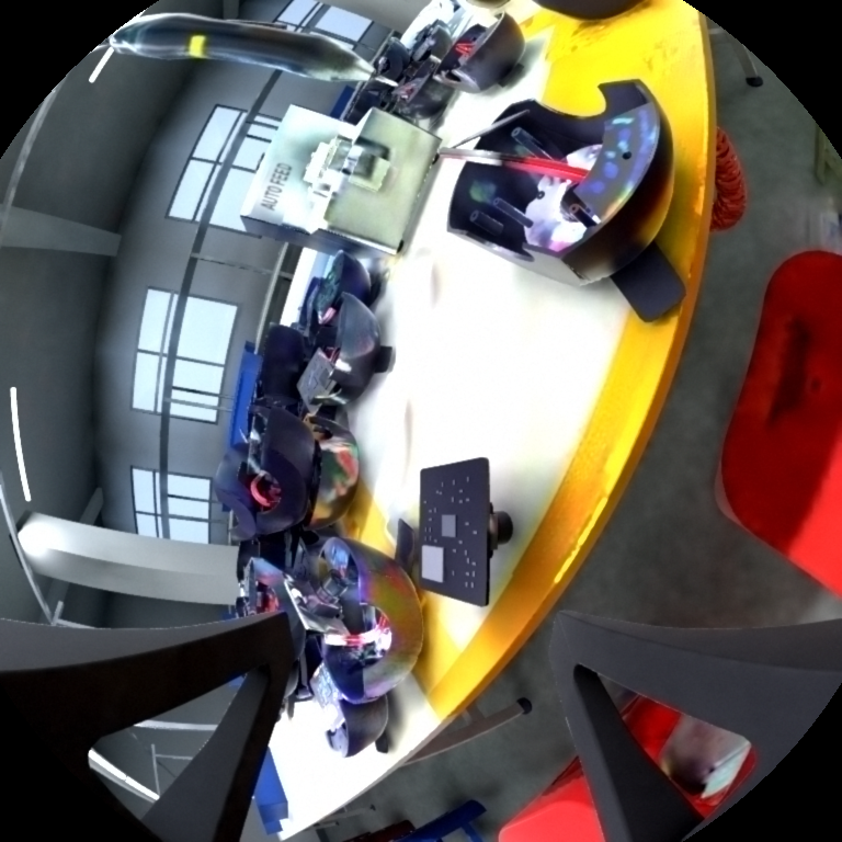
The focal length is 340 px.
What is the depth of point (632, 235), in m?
0.072
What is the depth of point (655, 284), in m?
0.088
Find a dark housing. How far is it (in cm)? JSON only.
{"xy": [353, 660], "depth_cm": 18.9}
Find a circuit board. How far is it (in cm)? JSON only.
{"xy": [446, 515], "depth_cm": 12.3}
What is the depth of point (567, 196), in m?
0.115
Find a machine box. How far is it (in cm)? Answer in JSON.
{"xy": [334, 192], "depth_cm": 22.0}
